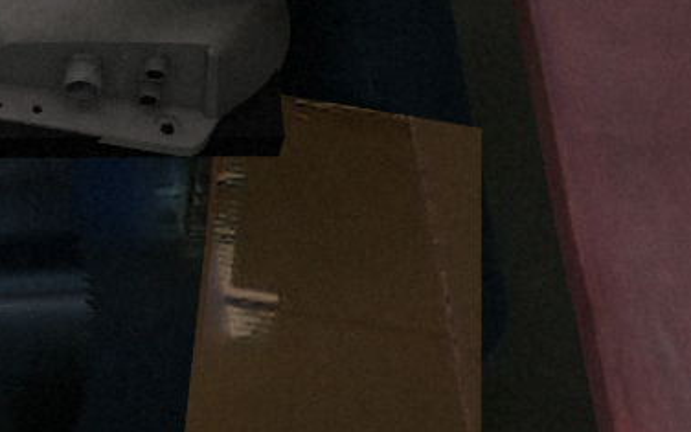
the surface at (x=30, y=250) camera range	2.66 metres.
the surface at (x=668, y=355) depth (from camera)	2.31 metres.
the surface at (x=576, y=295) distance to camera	2.35 metres.
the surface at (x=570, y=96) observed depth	2.38 metres.
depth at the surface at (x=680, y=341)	2.32 metres.
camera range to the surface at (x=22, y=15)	2.24 metres.
